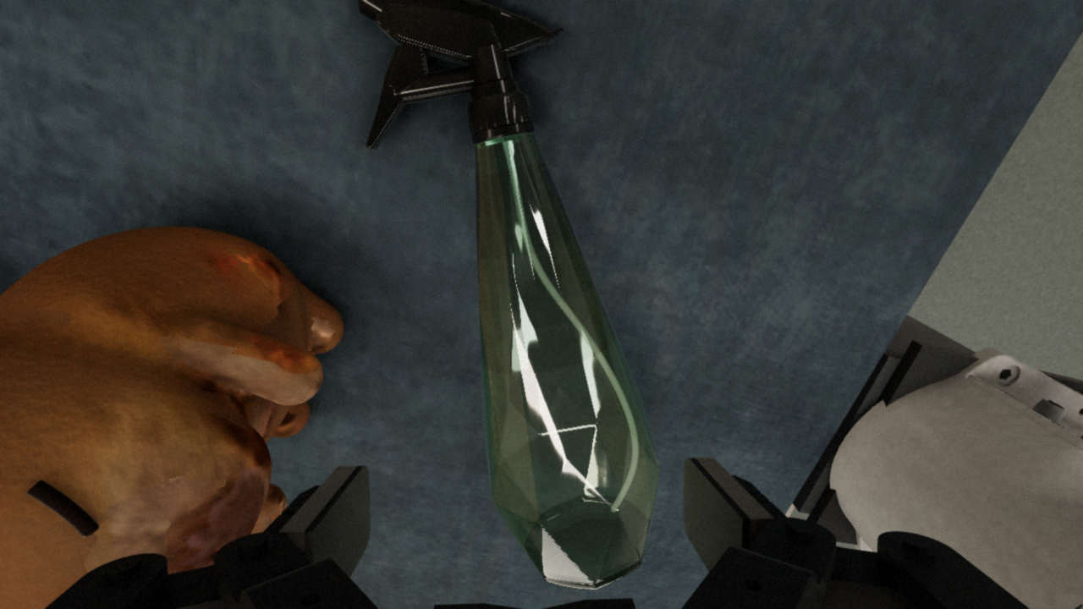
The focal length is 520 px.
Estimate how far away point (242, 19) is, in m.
0.243
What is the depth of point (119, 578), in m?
0.084
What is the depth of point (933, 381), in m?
0.353
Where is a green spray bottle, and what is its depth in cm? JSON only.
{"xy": [534, 375], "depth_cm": 24.6}
